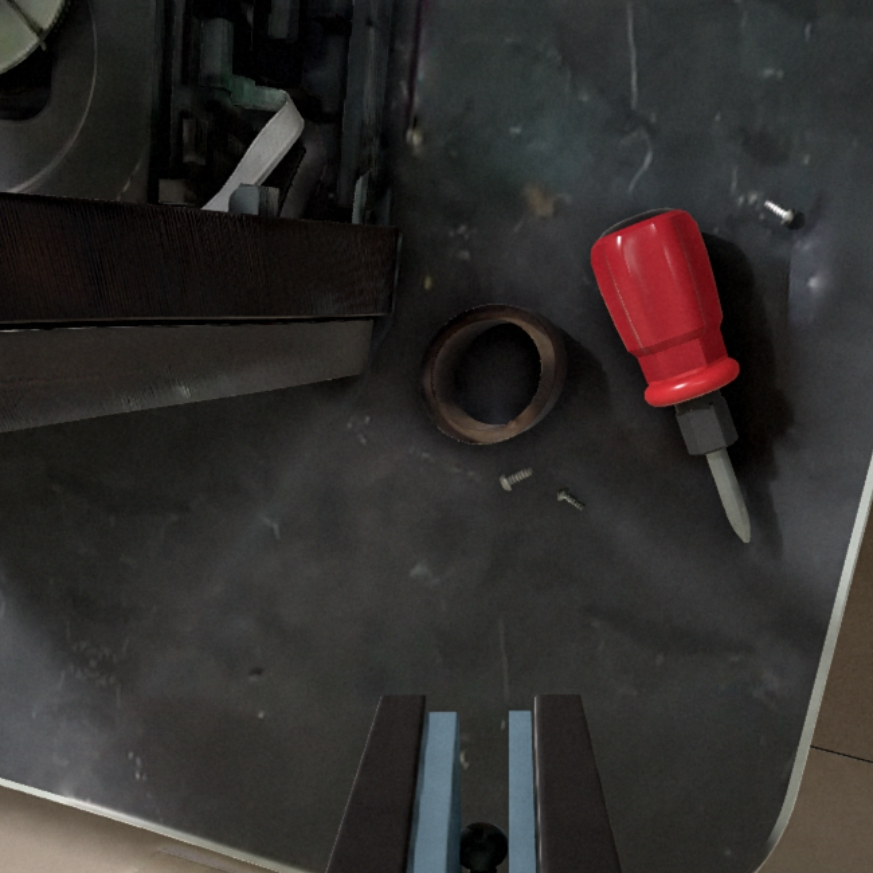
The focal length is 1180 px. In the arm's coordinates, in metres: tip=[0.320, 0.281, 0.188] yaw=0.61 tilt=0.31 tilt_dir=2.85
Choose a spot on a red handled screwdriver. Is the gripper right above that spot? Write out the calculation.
Red handled screwdriver: pixel (674, 335)
Where the gripper would land: (658, 476)
Offset right in the picture ~ 0.005 m
Offset up in the picture ~ 0.042 m
Picture right, in the arm's axes = (cos(yaw), sin(yaw)) = (cos(0.61), sin(0.61)) = (0.820, 0.573)
Picture up, in the arm's axes = (-sin(yaw), cos(yaw)) = (-0.573, 0.820)
Move = offset right * picture right + offset up * picture up = 0.005 * (0.820, 0.573) + 0.042 * (-0.573, 0.820) = (-0.020, 0.037) m
Goal = tip + move = (0.320, 0.281) + (-0.020, 0.037) = (0.300, 0.318) m
Length of the move = sqrt((-0.020)**2 + 0.037**2) = 0.042 m
Lined up (within 0.02 m)? 0.042 >= 0.02, so no
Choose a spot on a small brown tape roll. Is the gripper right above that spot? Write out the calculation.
Small brown tape roll: pixel (446, 345)
Where the gripper would land: (658, 476)
Offset right in the picture ~ -0.060 m
Offset up in the picture ~ 0.038 m
Picture right, in the arm's axes = (cos(yaw), sin(yaw)) = (cos(0.61), sin(0.61)) = (0.820, 0.573)
Picture up, in the arm's axes = (-sin(yaw), cos(yaw)) = (-0.573, 0.820)
Move = offset right * picture right + offset up * picture up = -0.060 * (0.820, 0.573) + 0.038 * (-0.573, 0.820) = (-0.071, -0.003) m
Goal = tip + move = (0.320, 0.281) + (-0.071, -0.003) = (0.249, 0.278) m
Length of the move = sqrt((-0.071)**2 + (-0.003)**2) = 0.071 m
Lined up (within 0.02 m)? 0.071 >= 0.02, so no
